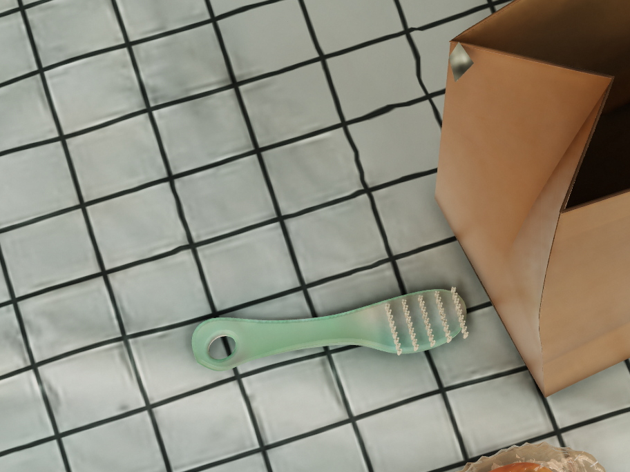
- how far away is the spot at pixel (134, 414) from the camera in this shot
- Approximately 1022 millimeters.
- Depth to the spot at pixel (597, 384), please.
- Approximately 1022 millimeters.
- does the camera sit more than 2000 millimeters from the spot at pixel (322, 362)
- No.
